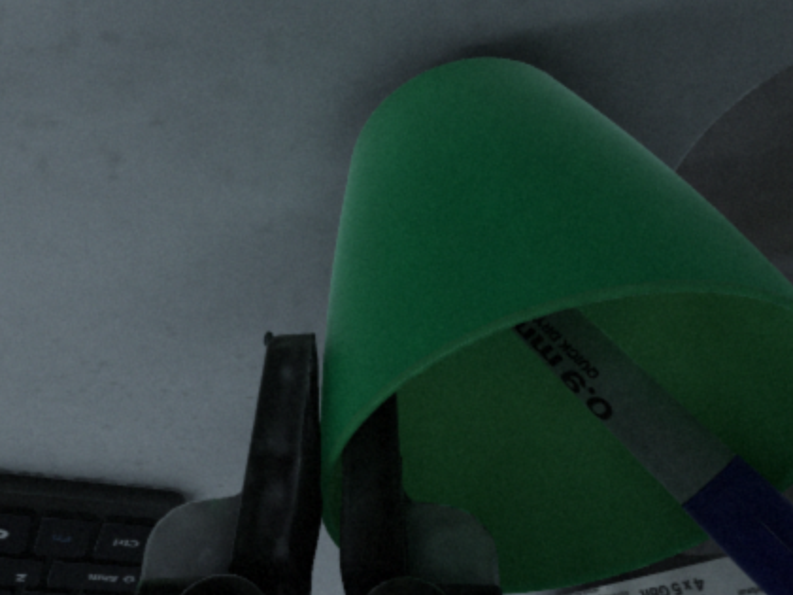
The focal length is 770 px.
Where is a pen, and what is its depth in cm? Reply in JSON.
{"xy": [578, 342], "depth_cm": 13.1}
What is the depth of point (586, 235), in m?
0.094
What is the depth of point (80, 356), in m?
0.207
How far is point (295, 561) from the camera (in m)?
0.093
